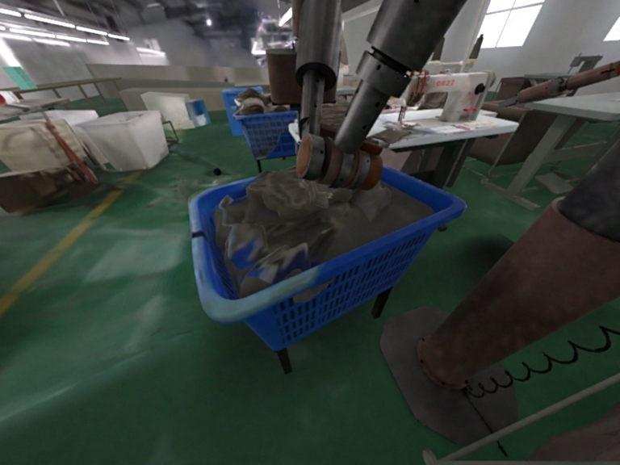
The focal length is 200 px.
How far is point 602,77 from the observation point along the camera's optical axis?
0.60 metres

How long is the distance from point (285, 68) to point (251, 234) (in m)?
0.35

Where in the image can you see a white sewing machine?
(467, 86)

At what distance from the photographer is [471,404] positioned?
0.77 meters

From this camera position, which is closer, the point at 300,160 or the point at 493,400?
the point at 300,160

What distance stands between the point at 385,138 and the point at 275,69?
2.255 ft

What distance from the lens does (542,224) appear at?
1.371 feet

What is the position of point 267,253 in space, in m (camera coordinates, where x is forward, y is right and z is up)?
(0.481, -0.103, -0.050)

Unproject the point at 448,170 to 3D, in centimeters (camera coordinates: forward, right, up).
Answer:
(142.3, 99.3, 44.3)

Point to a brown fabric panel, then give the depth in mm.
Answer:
(319, 197), 558 mm

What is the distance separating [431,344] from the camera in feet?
2.69

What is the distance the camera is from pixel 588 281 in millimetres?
371

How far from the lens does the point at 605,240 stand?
0.33m

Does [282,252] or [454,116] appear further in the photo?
[454,116]

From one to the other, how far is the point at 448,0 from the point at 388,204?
0.50 metres

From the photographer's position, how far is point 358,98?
0.23 metres

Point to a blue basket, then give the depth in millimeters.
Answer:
(259,309), 348 millimeters

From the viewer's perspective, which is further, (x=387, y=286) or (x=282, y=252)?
(x=387, y=286)

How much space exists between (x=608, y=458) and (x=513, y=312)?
0.27 m

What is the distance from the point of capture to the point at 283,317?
0.49 metres
